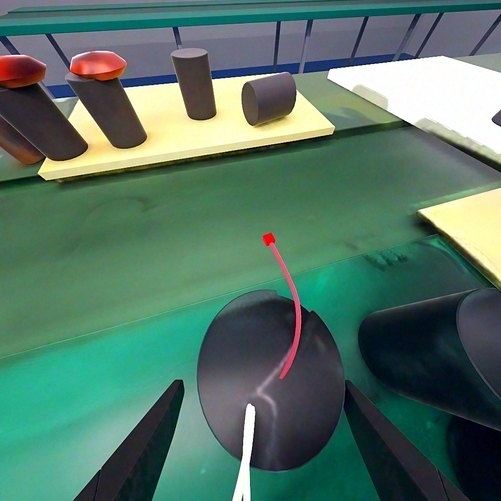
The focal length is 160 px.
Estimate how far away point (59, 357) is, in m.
0.17
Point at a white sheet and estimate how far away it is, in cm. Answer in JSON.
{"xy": [427, 99], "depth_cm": 43.1}
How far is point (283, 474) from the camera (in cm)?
12.9
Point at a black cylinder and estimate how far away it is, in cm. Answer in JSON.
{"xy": [294, 366], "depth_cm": 8.2}
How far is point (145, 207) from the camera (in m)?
0.30
